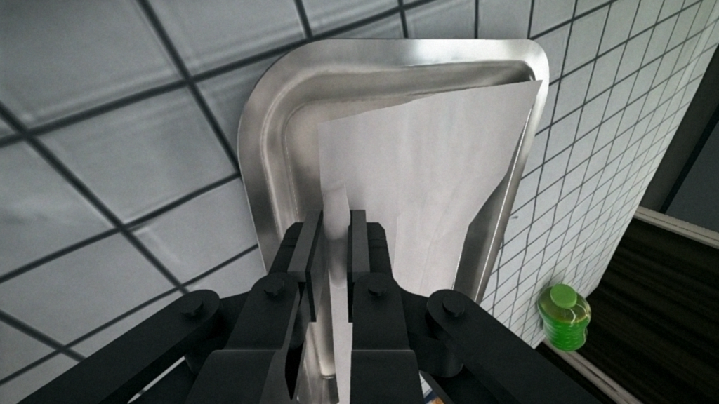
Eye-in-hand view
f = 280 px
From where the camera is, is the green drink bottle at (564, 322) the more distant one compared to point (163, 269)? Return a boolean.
true

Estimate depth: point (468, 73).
5.7 inches

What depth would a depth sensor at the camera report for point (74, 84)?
3.3 inches

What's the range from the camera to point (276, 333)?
2.4 inches

